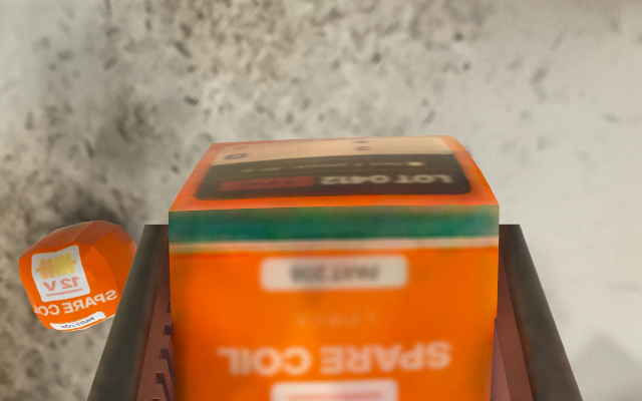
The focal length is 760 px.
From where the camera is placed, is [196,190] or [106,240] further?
[106,240]

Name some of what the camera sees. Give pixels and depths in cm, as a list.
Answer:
- orange packet (58, 283): 23.4 cm

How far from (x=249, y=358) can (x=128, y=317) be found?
1.9 centimetres

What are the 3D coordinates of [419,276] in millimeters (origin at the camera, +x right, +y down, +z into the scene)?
(14, 11, 111)

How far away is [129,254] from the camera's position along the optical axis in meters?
0.244

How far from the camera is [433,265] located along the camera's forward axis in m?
0.110

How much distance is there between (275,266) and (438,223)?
0.080ft

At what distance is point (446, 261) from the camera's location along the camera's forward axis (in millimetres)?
110

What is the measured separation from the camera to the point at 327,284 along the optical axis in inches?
4.36

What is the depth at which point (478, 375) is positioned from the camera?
11.5 cm

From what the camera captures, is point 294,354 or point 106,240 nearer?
point 294,354

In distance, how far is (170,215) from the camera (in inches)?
4.31

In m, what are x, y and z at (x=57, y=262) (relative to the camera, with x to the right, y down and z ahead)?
(-0.080, 0.019, 0.233)

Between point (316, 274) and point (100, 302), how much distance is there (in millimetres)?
142

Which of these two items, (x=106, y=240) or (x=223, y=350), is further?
(x=106, y=240)

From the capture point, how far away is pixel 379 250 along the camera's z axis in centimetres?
11.0

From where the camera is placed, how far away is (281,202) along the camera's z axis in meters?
0.111
